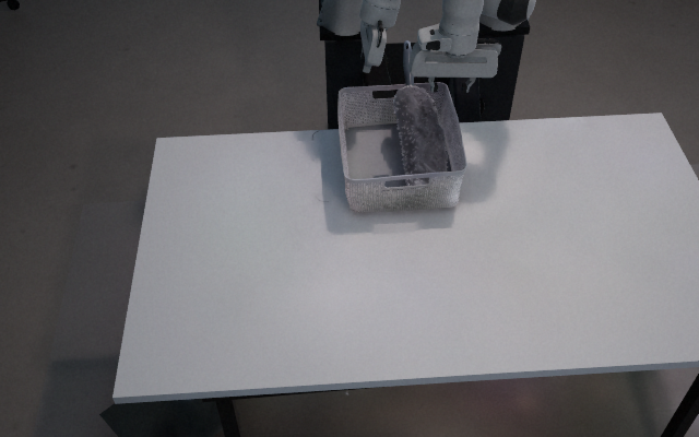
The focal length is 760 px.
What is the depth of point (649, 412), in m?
2.27
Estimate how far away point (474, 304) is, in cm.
161.3
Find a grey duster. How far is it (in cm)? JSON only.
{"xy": [418, 126], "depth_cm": 182.1}
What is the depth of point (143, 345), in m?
1.55
